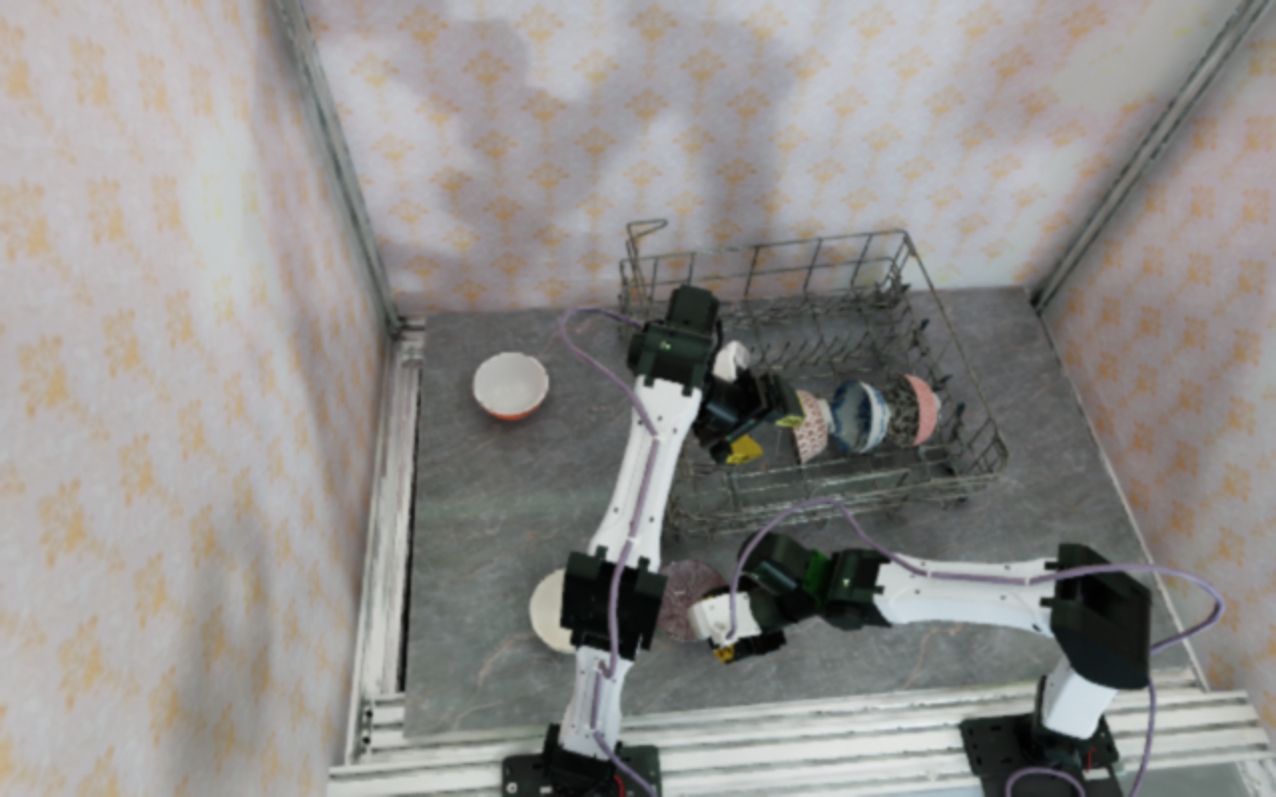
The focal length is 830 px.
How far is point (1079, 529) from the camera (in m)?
1.28
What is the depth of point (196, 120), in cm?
74.3
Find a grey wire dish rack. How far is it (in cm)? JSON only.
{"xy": [886, 299], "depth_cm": 146.3}
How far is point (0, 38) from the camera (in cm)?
48.6
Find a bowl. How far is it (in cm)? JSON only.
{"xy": [513, 383], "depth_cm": 135.4}
